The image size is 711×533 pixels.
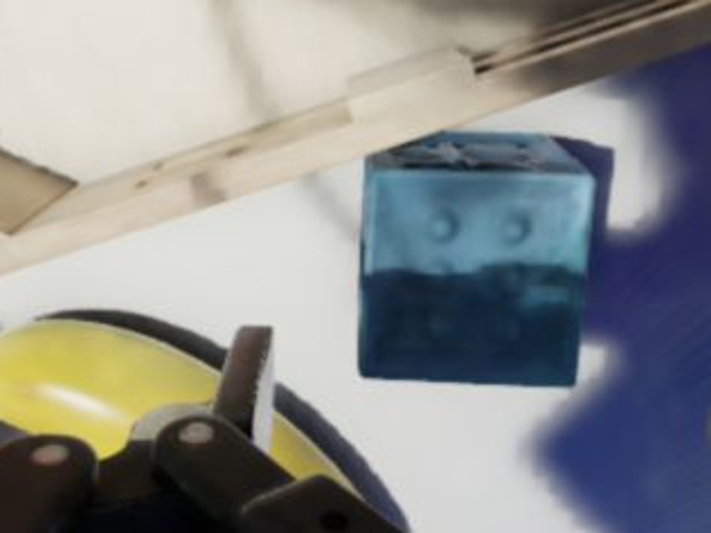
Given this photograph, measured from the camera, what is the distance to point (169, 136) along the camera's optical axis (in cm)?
23.0

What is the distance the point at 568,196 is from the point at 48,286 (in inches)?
6.39

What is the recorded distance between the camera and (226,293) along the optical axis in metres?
0.25

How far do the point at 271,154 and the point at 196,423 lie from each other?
86mm

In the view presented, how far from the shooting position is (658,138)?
0.23m

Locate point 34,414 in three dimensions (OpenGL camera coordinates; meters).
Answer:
(-0.091, -0.041, -0.225)

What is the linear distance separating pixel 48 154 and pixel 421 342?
0.410 ft

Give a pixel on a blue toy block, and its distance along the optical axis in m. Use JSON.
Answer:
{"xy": [498, 302], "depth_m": 0.198}

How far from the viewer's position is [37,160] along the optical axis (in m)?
0.23

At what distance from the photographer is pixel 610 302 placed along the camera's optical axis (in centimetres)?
25.4

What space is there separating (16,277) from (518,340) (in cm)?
15.6

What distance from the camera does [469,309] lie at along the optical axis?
0.20 m

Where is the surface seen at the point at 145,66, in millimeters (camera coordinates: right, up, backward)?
(-62, 59, -222)

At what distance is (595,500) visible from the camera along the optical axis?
278 mm

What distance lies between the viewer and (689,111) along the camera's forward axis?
23.3 cm
